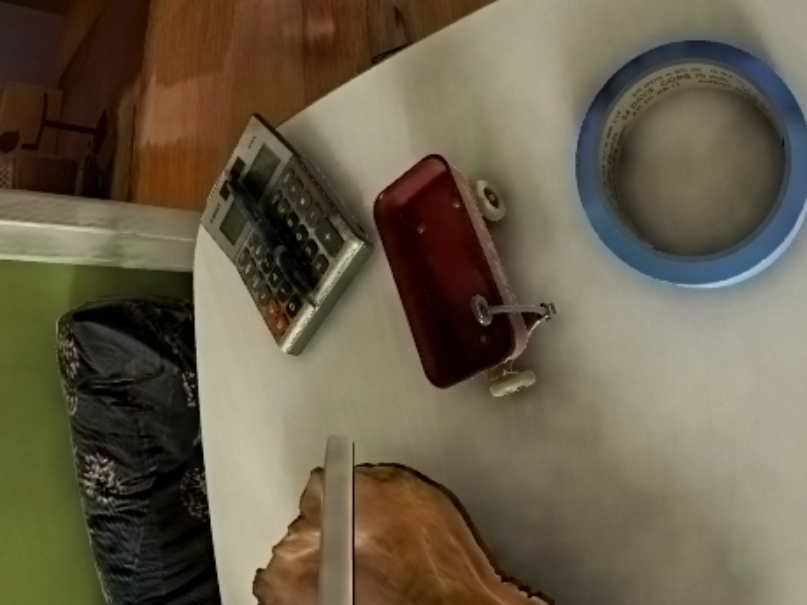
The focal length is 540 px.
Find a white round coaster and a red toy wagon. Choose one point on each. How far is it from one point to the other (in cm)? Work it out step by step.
White round coaster: pixel (334, 505), depth: about 11.9 cm
Red toy wagon: pixel (448, 256), depth: about 25.2 cm
Gap across the image: about 7.9 cm
Depth gap = 25.2 - 11.9 = 13.3 cm
Distance = sqrt(gap across the image^2 + depth gap^2) = sqrt(7.9^2 + 13.3^2) = 15.5 cm
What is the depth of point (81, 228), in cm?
87.7
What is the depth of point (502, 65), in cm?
26.3
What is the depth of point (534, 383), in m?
0.24
